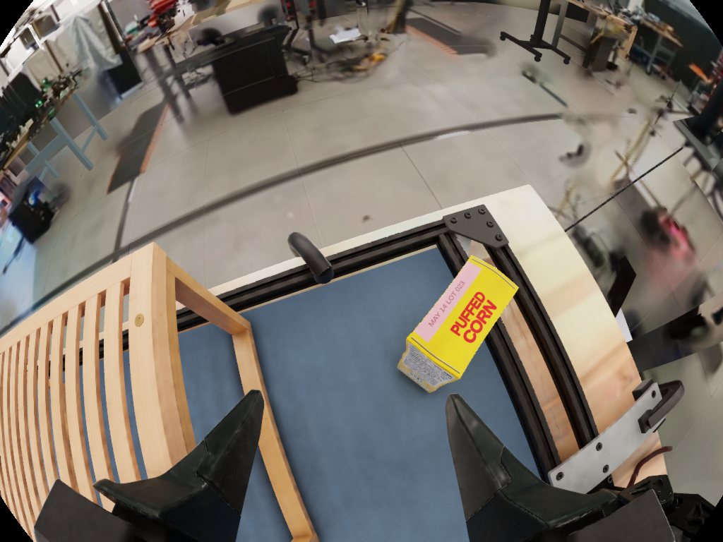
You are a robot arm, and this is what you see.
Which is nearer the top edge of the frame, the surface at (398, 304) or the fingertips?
the surface at (398, 304)

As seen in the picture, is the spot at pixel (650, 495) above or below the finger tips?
below

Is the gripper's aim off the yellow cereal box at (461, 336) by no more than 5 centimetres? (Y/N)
N

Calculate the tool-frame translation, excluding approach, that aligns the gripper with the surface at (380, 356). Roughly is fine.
right 2 centimetres, then down 10 centimetres

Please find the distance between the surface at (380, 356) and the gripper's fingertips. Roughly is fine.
17 centimetres

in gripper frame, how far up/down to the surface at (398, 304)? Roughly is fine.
down 7 centimetres

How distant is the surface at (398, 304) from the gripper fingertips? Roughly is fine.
20 centimetres

